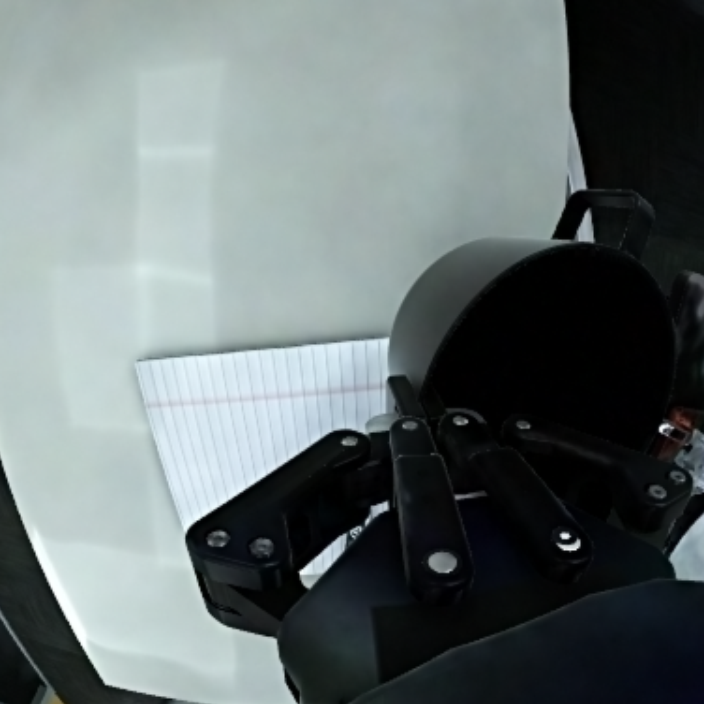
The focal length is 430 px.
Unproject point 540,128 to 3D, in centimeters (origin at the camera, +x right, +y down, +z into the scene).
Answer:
(13.3, -15.2, 25.3)

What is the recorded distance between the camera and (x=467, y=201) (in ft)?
0.876

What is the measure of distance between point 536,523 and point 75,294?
306mm

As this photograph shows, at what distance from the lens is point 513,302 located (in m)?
0.228

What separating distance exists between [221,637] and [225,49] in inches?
21.24

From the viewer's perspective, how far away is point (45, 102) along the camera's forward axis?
213 millimetres

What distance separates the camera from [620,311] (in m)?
0.184

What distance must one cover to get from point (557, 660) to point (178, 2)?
338 mm

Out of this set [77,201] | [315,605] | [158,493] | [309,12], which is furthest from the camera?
[158,493]

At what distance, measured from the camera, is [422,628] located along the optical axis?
6.2cm

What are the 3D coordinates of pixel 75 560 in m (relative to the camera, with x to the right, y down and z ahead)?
(-0.275, 0.215, 0.341)

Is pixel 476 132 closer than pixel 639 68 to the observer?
Yes

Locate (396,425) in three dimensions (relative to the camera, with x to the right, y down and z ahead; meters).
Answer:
(0.013, 0.021, 0.125)

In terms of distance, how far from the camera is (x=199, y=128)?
9.28 inches

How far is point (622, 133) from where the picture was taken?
1.238 m

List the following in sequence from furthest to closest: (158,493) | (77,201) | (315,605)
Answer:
1. (158,493)
2. (77,201)
3. (315,605)

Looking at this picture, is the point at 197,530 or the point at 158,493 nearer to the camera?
the point at 197,530

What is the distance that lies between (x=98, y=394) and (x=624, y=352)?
345 millimetres

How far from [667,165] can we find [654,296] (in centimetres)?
174.4

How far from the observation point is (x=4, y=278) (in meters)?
0.249

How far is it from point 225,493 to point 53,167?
0.907 feet

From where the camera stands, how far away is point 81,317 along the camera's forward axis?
0.878 ft

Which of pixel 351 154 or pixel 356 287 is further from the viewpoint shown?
pixel 356 287
